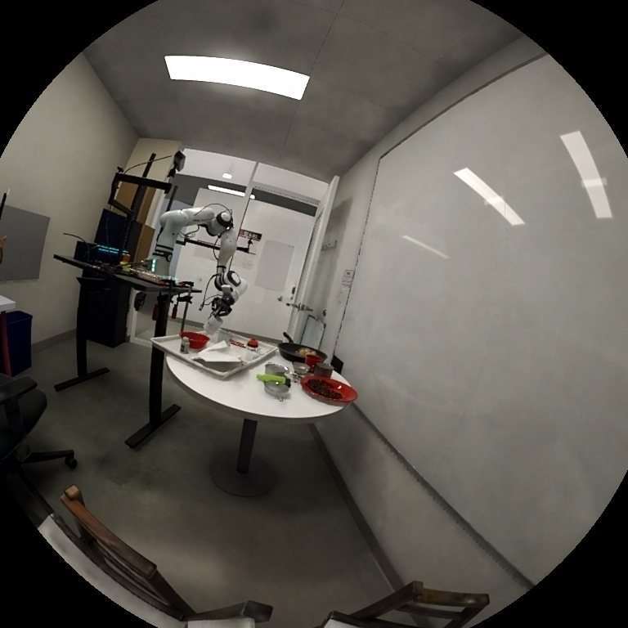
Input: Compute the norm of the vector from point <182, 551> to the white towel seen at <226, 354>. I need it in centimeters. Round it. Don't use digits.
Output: Ninety-three centimetres.
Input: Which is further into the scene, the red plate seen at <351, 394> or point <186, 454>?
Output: Point <186, 454>.
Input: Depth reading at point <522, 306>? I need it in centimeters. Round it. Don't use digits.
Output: Fifty-three centimetres.
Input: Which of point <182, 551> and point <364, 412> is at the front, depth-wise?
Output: Point <182, 551>.
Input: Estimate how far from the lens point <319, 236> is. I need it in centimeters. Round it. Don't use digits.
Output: Two hundred four centimetres.
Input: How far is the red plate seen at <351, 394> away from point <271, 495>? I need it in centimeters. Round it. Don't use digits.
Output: Seventy-eight centimetres.
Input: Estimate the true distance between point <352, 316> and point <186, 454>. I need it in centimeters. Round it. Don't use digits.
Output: One hundred forty-four centimetres.
